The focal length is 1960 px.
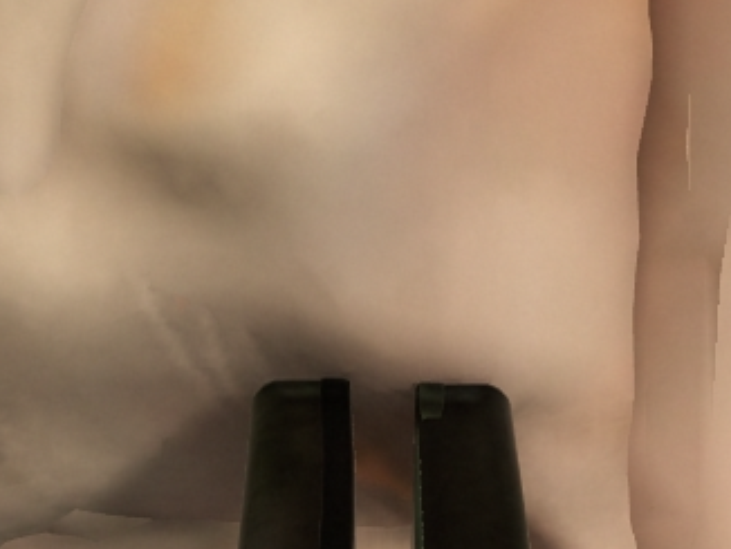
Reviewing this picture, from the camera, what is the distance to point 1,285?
12.6 centimetres

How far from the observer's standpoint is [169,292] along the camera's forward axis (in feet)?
0.417

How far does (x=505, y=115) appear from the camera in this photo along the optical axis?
12.2cm

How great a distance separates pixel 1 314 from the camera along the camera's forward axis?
127 mm

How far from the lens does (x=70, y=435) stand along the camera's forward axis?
0.137 metres

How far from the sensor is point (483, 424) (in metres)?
0.124

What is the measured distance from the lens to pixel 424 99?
0.393ft

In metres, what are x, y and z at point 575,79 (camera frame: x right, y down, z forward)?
(0.013, -0.012, 0.123)

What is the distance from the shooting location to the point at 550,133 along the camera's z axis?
0.408ft

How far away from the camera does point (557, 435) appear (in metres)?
0.138

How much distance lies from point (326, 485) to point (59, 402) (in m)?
0.025

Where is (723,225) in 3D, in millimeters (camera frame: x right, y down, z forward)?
(24, -3, 131)

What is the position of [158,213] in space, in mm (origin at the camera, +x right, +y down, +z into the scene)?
(-13, -4, 125)

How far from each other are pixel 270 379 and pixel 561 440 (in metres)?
0.022

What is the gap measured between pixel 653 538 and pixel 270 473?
4.0 centimetres

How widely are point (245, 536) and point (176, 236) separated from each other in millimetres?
21
